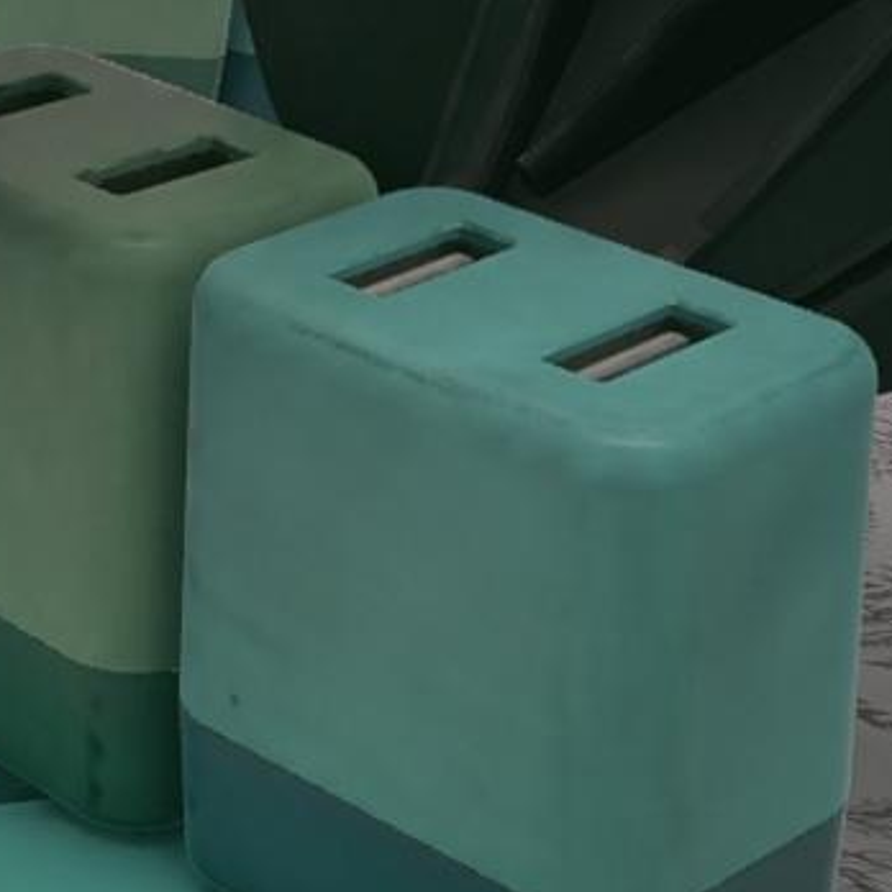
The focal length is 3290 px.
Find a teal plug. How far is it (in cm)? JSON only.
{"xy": [639, 657], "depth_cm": 19.2}
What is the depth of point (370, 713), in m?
0.208
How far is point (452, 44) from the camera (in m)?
0.237
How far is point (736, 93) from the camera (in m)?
0.273
